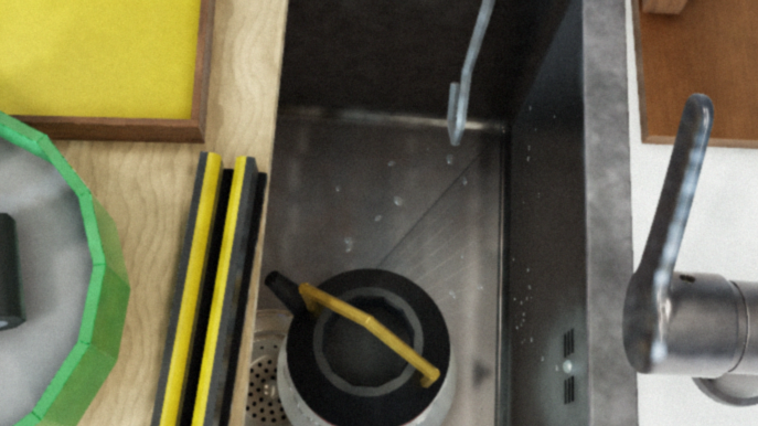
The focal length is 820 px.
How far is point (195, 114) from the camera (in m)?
0.395
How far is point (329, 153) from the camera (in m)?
0.653
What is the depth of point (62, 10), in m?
0.426
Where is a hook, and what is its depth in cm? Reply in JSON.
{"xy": [486, 14], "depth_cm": 37.0}
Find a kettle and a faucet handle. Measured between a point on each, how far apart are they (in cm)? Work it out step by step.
Kettle: at (364, 318), depth: about 41.5 cm
Faucet handle: at (659, 318), depth: about 31.4 cm
Gap in the image plane: about 11.4 cm
Depth gap = 41.5 - 31.4 = 10.1 cm
Total distance = sqrt(gap in the image plane^2 + depth gap^2) = sqrt(11.4^2 + 10.1^2) = 15.2 cm
